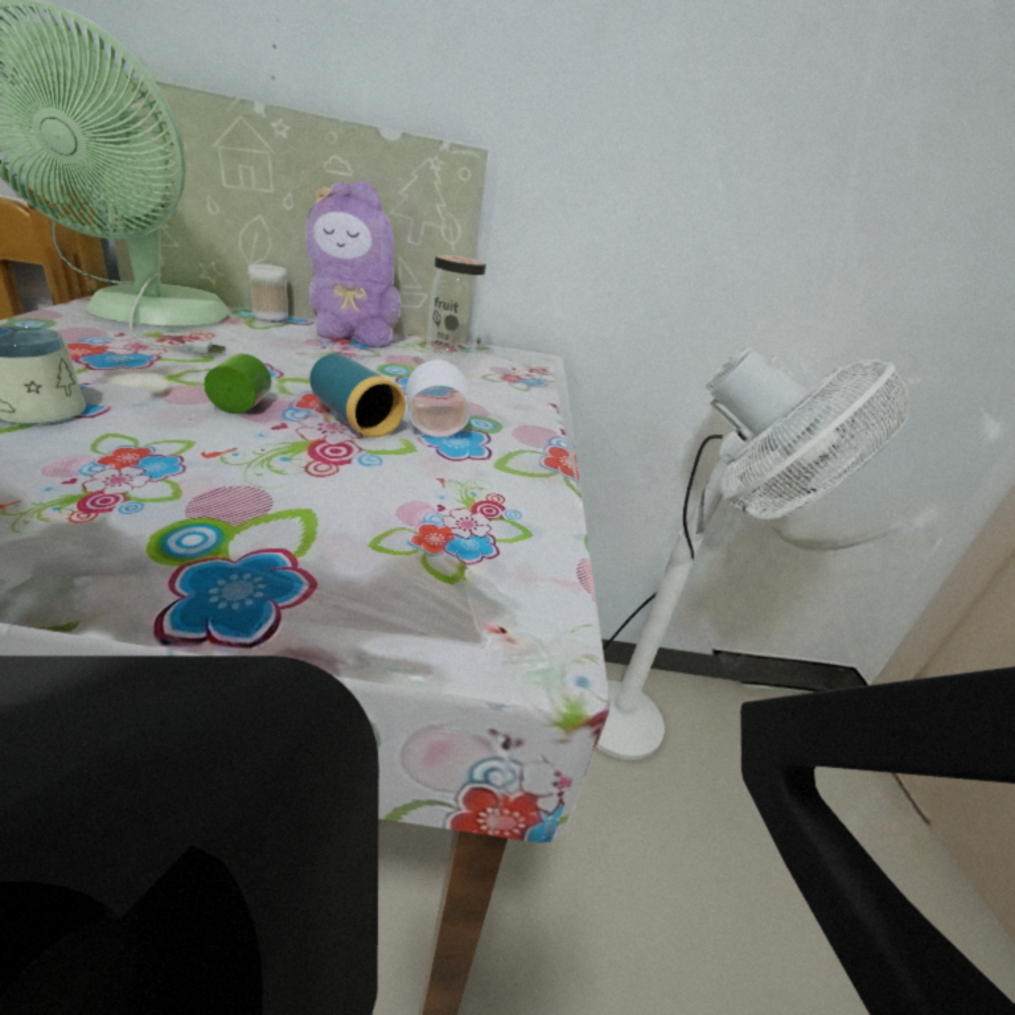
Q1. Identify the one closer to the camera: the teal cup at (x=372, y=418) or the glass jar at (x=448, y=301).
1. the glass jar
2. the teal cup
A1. 2

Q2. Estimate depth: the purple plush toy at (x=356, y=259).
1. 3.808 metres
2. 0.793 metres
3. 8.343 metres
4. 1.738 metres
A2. 2

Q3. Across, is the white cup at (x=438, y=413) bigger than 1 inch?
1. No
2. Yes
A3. 2

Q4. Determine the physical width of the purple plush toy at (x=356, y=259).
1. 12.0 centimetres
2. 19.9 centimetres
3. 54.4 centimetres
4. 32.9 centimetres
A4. 1

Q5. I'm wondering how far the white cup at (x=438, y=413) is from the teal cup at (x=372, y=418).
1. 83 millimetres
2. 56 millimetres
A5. 1

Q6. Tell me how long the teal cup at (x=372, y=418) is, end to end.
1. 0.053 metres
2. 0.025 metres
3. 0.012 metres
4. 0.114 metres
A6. 4

